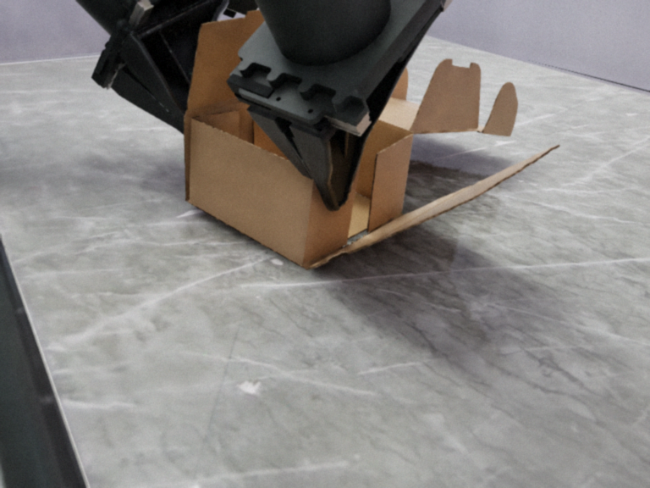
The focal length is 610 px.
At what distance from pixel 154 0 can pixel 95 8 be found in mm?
52

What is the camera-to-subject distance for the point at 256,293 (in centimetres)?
33.1

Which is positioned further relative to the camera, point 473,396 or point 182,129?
point 182,129

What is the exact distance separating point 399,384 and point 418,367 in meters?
0.016

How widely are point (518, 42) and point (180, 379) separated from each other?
79.1 cm

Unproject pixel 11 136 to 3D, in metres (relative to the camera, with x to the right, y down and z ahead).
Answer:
(-0.276, -0.094, 0.533)

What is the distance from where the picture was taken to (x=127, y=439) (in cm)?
23.9

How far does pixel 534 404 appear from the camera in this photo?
26.3 centimetres

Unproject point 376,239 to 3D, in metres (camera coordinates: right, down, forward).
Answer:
(0.027, -0.002, 0.314)

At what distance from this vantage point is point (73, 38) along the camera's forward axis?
0.830m

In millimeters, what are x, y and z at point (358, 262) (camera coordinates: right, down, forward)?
(20, 11, 364)

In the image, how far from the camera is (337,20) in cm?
25.4

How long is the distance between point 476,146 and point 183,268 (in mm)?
312

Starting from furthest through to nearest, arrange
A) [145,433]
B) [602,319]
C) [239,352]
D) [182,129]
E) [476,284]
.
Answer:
1. [182,129]
2. [476,284]
3. [602,319]
4. [239,352]
5. [145,433]

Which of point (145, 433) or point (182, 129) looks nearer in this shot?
point (145, 433)

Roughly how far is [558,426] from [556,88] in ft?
1.923

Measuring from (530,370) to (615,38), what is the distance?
2.072 feet

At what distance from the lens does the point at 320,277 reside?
347 millimetres

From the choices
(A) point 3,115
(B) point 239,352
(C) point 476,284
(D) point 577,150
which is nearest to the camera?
(B) point 239,352

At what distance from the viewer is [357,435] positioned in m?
0.245

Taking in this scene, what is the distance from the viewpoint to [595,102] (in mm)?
689

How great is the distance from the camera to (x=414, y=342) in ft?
0.977

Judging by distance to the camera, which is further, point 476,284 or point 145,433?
point 476,284
